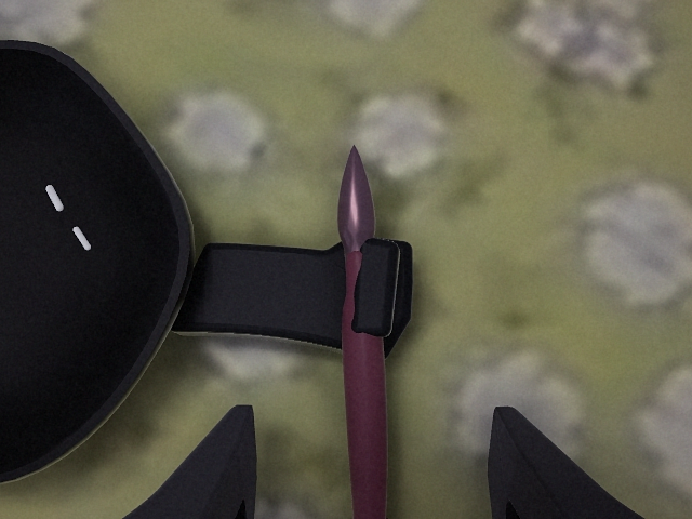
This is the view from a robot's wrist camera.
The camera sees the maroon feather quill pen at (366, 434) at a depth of 13.1 cm.
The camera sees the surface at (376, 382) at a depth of 13.2 cm.
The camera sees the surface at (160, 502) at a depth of 9.5 cm.
